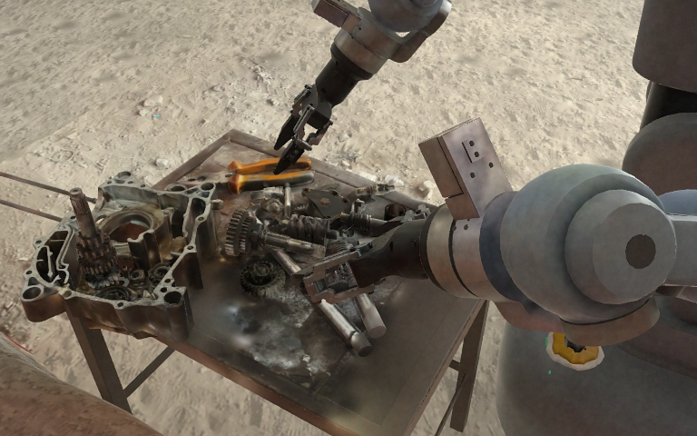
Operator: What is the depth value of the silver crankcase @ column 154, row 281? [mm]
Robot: 792
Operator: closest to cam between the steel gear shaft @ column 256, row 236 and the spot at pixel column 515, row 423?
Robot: steel gear shaft @ column 256, row 236
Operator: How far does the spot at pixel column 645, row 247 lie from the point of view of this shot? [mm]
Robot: 351
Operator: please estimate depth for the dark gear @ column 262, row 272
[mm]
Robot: 819
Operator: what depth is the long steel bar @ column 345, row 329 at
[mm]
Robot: 738
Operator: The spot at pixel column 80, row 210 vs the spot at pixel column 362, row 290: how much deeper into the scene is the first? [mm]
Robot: 186
